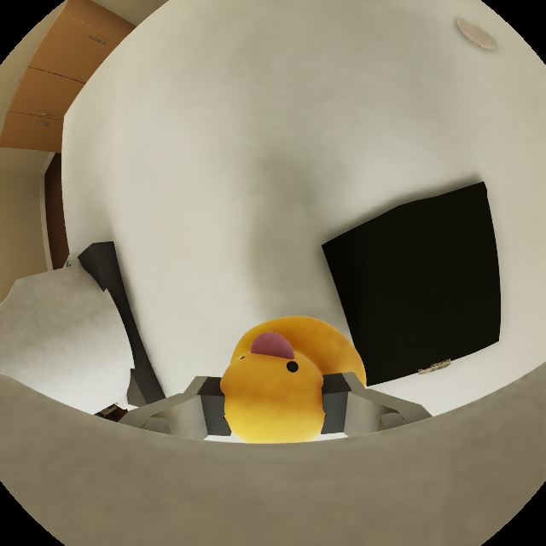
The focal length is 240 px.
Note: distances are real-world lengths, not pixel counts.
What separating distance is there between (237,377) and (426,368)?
120 millimetres

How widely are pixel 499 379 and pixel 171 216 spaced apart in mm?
277

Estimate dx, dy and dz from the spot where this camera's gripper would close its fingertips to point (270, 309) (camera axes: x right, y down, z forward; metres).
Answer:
(-0.002, -0.024, 0.065)

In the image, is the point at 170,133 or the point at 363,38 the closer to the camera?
the point at 363,38

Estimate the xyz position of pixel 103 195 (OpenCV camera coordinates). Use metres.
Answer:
(-0.184, -0.084, 0.201)

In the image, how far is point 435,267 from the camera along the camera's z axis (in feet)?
0.36

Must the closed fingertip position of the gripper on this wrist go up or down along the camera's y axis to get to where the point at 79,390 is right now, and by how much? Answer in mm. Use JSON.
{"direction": "down", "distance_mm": 53}

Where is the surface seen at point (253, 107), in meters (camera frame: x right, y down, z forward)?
(-0.013, -0.113, 0.133)

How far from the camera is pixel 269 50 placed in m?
0.12

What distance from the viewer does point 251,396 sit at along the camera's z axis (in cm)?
6.3

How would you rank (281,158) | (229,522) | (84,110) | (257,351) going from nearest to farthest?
(229,522) → (257,351) → (281,158) → (84,110)

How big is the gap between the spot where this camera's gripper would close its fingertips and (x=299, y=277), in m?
0.07

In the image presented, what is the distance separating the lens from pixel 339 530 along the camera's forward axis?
0.01 meters

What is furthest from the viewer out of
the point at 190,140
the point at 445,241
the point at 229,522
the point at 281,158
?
the point at 190,140

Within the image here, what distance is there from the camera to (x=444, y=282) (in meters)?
0.11

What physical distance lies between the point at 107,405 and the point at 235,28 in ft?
1.24

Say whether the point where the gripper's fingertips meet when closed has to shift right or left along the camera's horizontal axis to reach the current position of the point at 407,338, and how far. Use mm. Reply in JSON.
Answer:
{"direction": "right", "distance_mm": 78}

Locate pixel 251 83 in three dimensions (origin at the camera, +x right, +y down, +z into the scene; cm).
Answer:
(-1.6, -13.6, 13.1)

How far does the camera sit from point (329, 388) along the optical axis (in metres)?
0.07

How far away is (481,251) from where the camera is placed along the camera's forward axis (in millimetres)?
97

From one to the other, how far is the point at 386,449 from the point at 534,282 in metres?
0.16

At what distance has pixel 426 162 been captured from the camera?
0.343ft

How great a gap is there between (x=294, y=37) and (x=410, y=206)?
15.1 centimetres

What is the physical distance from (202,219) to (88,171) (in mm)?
206

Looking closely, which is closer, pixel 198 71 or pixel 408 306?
pixel 408 306

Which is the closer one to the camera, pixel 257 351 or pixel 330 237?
pixel 257 351

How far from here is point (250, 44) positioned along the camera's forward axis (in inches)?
4.89
